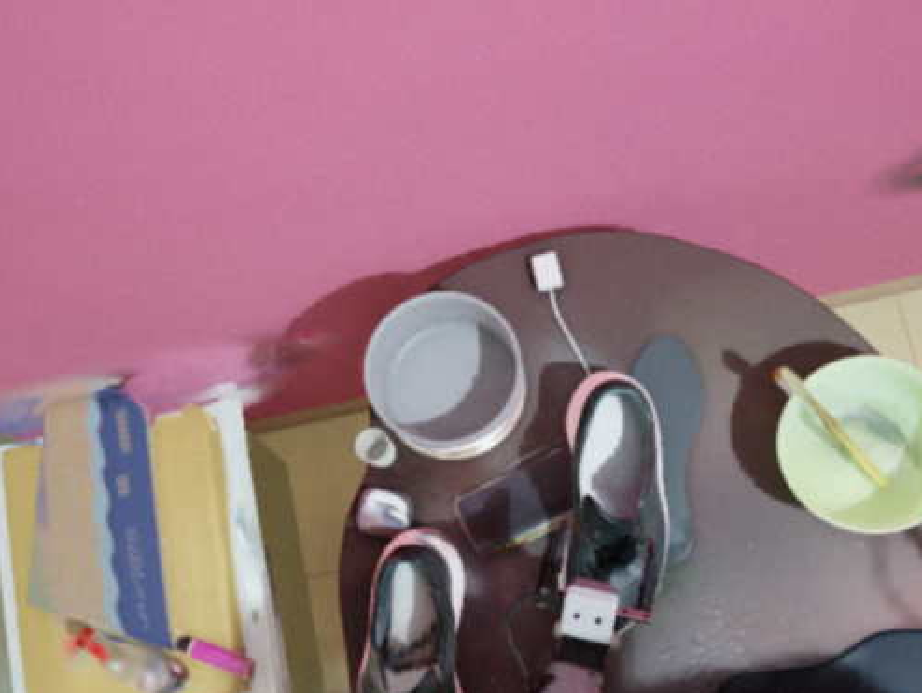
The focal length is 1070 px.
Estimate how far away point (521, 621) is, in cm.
120.2
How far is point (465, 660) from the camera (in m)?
1.20
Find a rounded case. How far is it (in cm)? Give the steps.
Location: (394, 516)
Edges: (358, 508), (410, 517)
Size in the image = sqrt((410 - 358)^2 + (517 - 508)^2) = 53 px
True size: about 6.2 cm
Distance = focal length * true size / size in the image = 1070 * 6.2 / 53 = 125.2 cm
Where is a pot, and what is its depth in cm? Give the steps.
Location: (417, 361)
Edges: (388, 314), (507, 434)
Size in the image = sqrt((507 - 388)^2 + (434 - 314)^2) = 169 px
True size: about 19.2 cm
Distance = focal length * true size / size in the image = 1070 * 19.2 / 169 = 121.6 cm
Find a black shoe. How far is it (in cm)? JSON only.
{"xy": [422, 587], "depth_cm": 118.1}
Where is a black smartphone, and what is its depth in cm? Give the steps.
Location: (538, 505)
Edges: (508, 474), (538, 535)
Size in the image = sqrt((538 - 508)^2 + (535 - 474)^2) = 68 px
True size: about 7.7 cm
Distance = focal length * true size / size in the image = 1070 * 7.7 / 68 = 121.2 cm
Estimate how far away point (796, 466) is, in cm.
117.9
